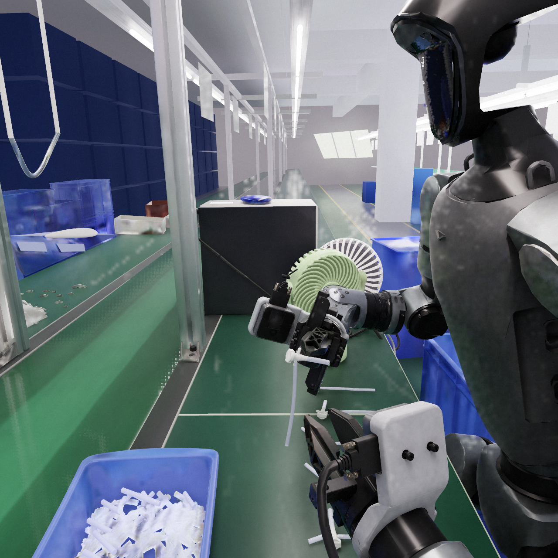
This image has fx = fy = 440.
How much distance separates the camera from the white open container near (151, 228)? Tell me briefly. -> From the lens, the white open container near (151, 228) is about 227.4 centimetres away.
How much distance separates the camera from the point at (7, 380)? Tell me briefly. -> From the lens, the point at (7, 380) is about 74.8 centimetres away.
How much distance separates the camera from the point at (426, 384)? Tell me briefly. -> From the lens, the point at (426, 384) is about 129.8 centimetres away.
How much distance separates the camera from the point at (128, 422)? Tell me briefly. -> From the lens, the point at (128, 422) is about 62.1 centimetres away.
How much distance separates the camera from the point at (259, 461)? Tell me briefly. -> From the lens, the point at (259, 461) is about 53.2 centimetres away.
